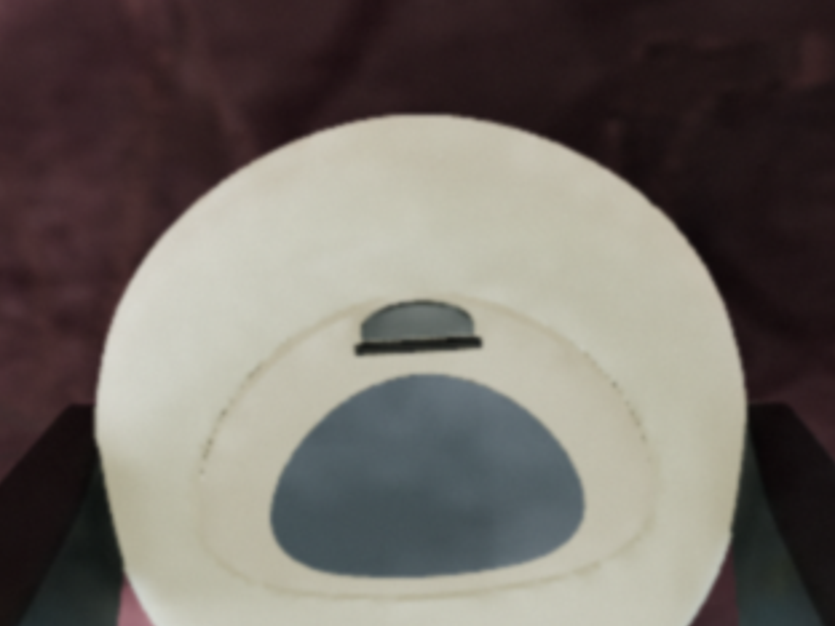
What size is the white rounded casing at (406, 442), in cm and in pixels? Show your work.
Real size ≈ 3.3 cm
Edges: (212, 442), (644, 442)
Size in pixels = 644 - 212 = 432 px
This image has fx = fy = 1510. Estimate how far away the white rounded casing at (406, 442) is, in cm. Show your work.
Distance from the camera = focal length · real size / size in pixels = 1510 · 3.3 / 432 = 11.5 cm
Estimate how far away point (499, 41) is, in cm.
14.4
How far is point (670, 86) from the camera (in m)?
0.147
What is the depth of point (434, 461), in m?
0.116
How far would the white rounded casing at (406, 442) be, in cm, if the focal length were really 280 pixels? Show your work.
Distance from the camera = focal length · real size / size in pixels = 280 · 3.3 / 432 = 2.1 cm
